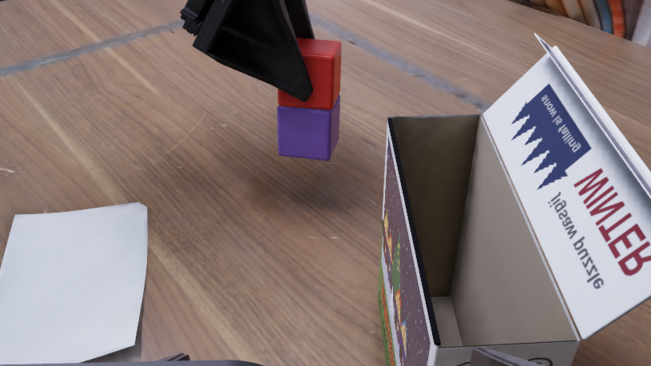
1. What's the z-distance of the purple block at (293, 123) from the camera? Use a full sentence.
By my estimate, the purple block at (293, 123) is 17.8 in from the camera.
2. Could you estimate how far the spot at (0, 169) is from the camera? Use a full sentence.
Measured from the camera, the spot at (0, 169) is 21.7 in away.
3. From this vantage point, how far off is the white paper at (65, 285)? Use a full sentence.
By my estimate, the white paper at (65, 285) is 17.3 in from the camera.
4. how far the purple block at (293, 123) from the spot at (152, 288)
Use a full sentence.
As the crow flies, the purple block at (293, 123) to the spot at (152, 288) is 6.1 in.
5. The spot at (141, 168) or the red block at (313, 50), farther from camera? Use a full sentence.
Seen from the camera, of the spot at (141, 168) and the red block at (313, 50) the further one is the spot at (141, 168).
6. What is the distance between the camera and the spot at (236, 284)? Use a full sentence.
Along the camera's viewing axis, the spot at (236, 284) is 17.2 in out.
